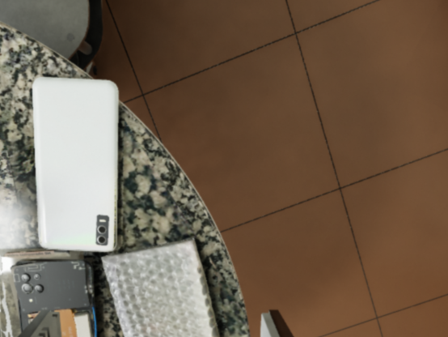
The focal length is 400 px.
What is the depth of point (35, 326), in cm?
14.2
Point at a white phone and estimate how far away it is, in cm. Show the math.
Location: (86, 205)
Edges: (73, 250), (75, 78)
Size in the image = √((75 - 73)² + (250 - 78)²) = 172 px
Actual size ≈ 15.6 cm
Depth = focal length · actual size / size in the image = 400 · 15.6 / 172 = 36.3 cm
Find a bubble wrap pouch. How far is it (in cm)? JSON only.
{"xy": [141, 289], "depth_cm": 39.2}
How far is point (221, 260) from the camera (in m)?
0.397
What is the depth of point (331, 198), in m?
1.143
